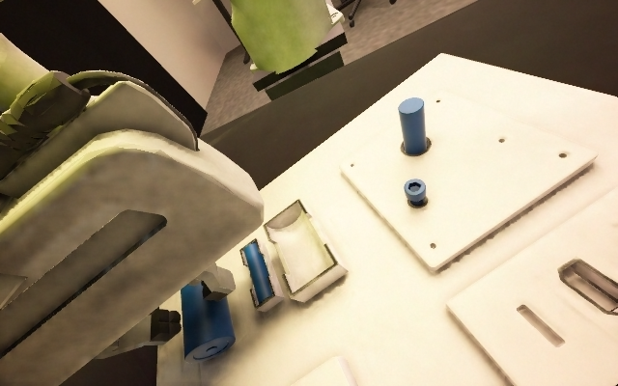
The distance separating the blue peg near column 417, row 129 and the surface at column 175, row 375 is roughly 26.2 centimetres.
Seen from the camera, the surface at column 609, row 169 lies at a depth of 12.2 centimetres.
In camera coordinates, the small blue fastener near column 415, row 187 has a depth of 14.2 centimetres.
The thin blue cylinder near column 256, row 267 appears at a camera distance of 17.5 centimetres.
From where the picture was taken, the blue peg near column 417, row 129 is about 15.1 centimetres away.
